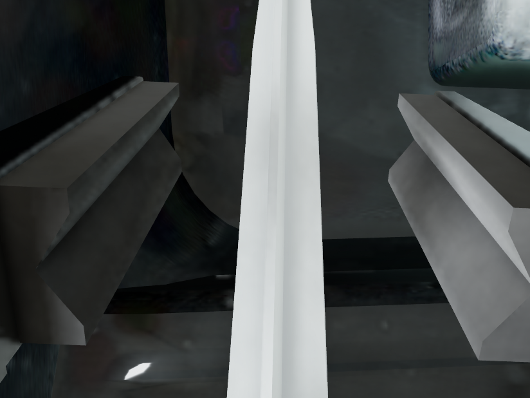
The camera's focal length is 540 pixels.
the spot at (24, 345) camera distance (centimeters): 15.7
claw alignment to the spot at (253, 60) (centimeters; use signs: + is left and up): 1.1, 0.5
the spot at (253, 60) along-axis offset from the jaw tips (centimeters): 7.6
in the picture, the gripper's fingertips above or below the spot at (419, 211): above
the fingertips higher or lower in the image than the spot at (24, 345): higher
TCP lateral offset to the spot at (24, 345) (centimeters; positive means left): 7.6
